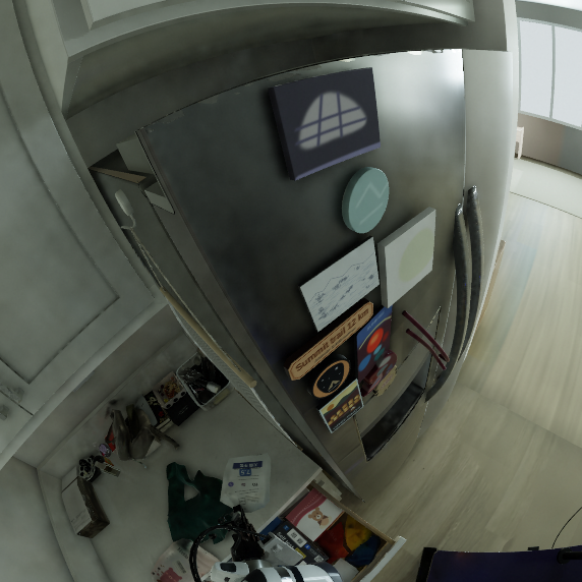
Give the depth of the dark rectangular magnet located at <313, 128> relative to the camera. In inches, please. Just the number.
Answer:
6.7
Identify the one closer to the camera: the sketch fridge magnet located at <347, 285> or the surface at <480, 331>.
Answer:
sketch fridge magnet located at <347, 285>
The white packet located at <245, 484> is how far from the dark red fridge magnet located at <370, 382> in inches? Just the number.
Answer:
19.7
